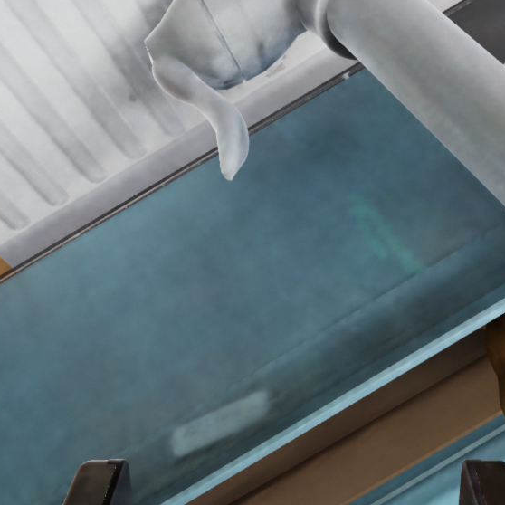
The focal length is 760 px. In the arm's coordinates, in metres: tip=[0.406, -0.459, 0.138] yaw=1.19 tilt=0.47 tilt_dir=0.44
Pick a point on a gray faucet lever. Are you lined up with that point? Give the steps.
Gray faucet lever: at (214, 44)
Going straight down, the gripper lands at: (109, 21)
Gap right in the picture ≈ 0.023 m
Gap up in the picture ≈ 0.016 m (measured parallel to the ground, though from here the point appears below the landing spot)
Picture right, in the arm's axes = (cos(yaw), sin(yaw)) = (cos(1.19), sin(1.19)) = (0.372, 0.928)
Picture up, in the arm's axes = (-sin(yaw), cos(yaw)) = (-0.928, 0.372)
Move = gap right × picture right + gap up × picture up = 0.023 × (0.372, 0.928) + 0.016 × (-0.928, 0.372) = (-0.006, 0.027) m
Target = tip + move = (0.406, -0.459) + (-0.006, 0.027) = (0.400, -0.432) m
Distance to move = √((-0.006)² + 0.027²) = 0.028 m
Lined up (within 0.02 m)? 0.028 ≥ 0.02, so no
